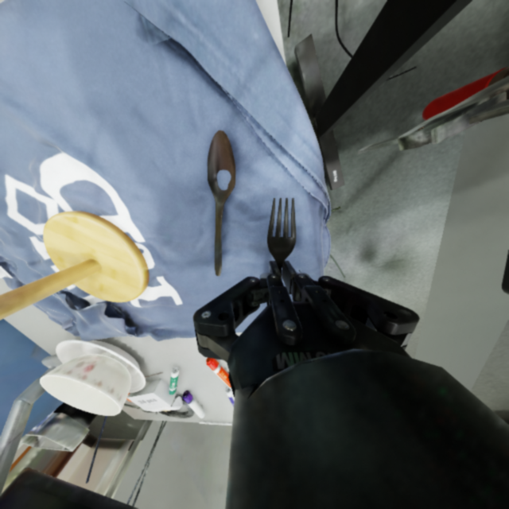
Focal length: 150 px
Give me the side offset to the wooden stand at pixel (110, 256), measured from the fingertips. Answer: Left by 24.9 cm
Give me the side offset to the dark plastic spoon at pixel (221, 157), measured from the fingertips. Answer: Left by 6.4 cm
In the wrist image, what vertical offset does the dark plastic spoon at pixel (221, 157) have from the end effector's pointing axis? Answer: Up by 11.9 cm
What is the forward (approach-axis) distance from the jaw tips to the wooden stand at pixel (110, 256)? Answer: ~6.0 cm
What's the range from the camera to the dark plastic spoon at pixel (221, 157)? Answer: ~16.2 cm
